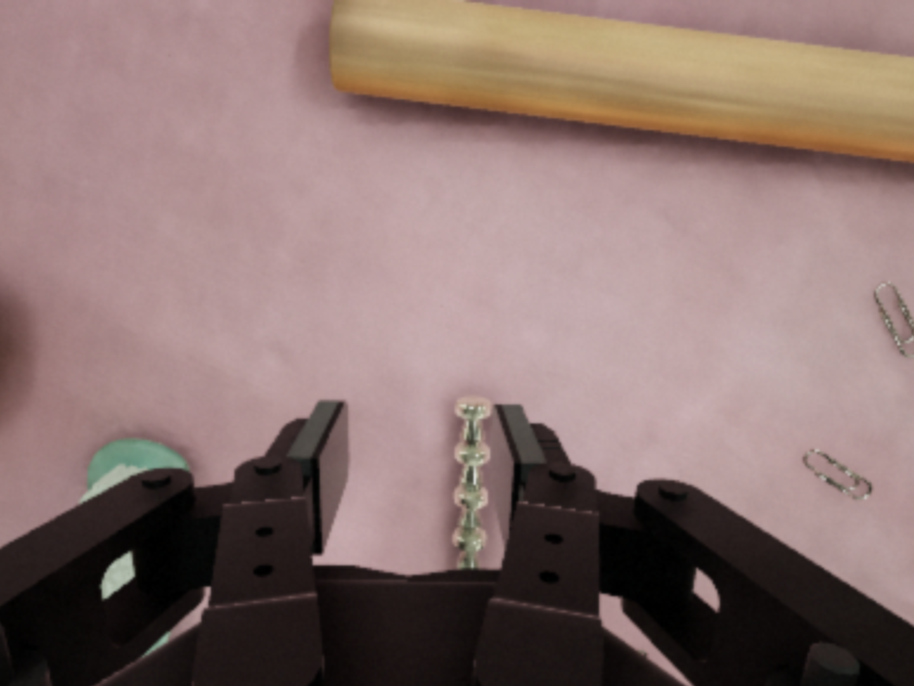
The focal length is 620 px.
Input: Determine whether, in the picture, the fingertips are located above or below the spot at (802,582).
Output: Above
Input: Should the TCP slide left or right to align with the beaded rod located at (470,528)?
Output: right
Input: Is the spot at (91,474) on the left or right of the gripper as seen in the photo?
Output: left
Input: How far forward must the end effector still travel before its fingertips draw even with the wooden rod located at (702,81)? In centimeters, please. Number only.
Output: 3.4
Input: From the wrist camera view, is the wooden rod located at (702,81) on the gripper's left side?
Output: No
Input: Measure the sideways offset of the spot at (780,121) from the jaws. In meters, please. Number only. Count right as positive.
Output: +0.095
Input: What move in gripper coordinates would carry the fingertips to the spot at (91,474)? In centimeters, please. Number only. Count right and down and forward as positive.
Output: [-11.5, +3.4, +5.1]
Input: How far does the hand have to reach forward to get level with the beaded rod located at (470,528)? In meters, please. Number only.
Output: 0.044
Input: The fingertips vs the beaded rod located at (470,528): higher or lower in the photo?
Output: Higher
